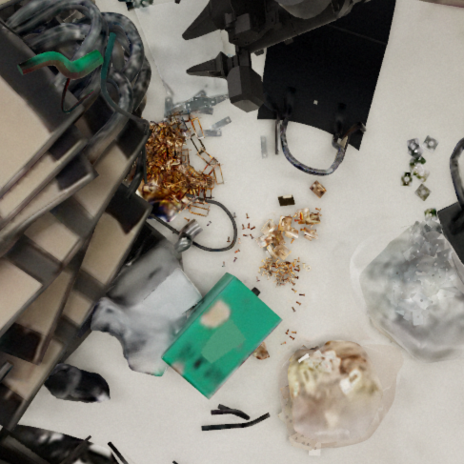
The green box sits 517 mm from the camera.
Along its longest axis, the green box measures 176 mm.
